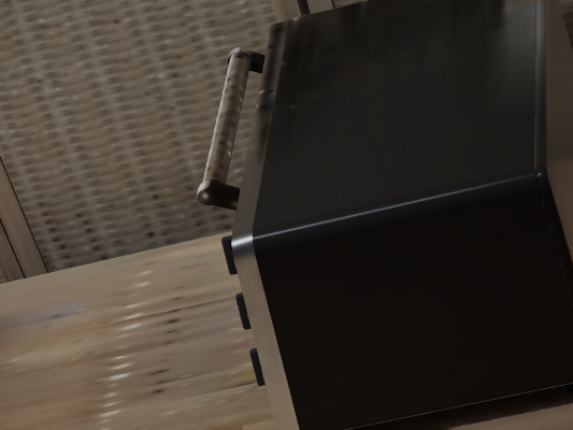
Question: Please tell me the depth of the black toaster oven at (371,191) as seen from the camera. Tell me briefly.
Answer: Roughly 7.5 feet from the viewpoint.

Question: What distance separates the black toaster oven at (371,191) from the point at (376,345)? Tell me briefly.
Answer: About 0.4 feet apart.

Question: the depth at the point at (376,345)? Tell me briefly.
Answer: Roughly 7.6 feet from the viewpoint.

Question: Please verify whether the lens is less than 5 feet from the point at (356,315). True or false?
Answer: False

